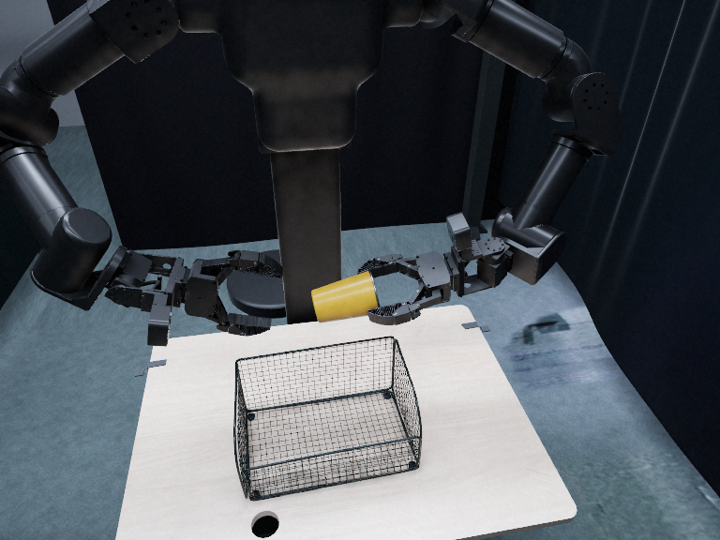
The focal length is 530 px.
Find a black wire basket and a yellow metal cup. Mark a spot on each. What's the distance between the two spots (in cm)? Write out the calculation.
Black wire basket: pixel (247, 491), depth ≈ 96.1 cm
Yellow metal cup: pixel (355, 304), depth ≈ 91.1 cm
Difference across the image ≈ 39.7 cm
Depth difference = 96.1 − 91.1 = 5.0 cm
Distance = √(difference across the image² + depth difference²) = √(39.7² + 5.0²) = 40.0 cm
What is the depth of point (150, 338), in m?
0.755
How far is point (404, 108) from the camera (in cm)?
255.9
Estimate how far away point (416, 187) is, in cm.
281.2
